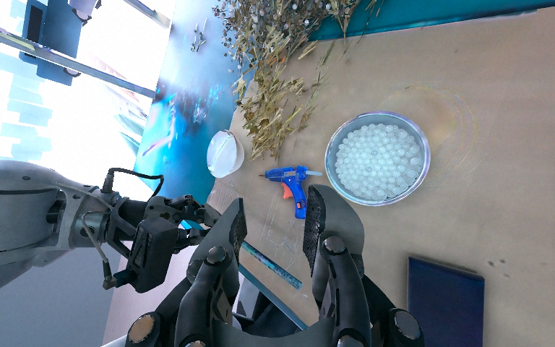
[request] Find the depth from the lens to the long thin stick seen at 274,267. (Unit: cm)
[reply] 25.4cm.
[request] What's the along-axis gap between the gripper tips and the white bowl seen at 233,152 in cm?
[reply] 34.7cm.
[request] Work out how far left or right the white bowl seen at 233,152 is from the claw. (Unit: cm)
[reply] Left by 11.4cm.
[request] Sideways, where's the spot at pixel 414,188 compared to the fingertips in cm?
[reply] Right by 16.0cm.
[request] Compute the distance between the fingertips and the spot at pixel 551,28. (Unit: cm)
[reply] 36.0cm.
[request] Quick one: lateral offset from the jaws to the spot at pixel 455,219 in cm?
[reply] Right by 22.9cm.
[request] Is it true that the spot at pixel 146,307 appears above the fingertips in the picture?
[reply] No.
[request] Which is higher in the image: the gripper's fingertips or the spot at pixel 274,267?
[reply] The gripper's fingertips.
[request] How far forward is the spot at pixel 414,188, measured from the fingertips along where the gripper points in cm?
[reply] 6.4cm.
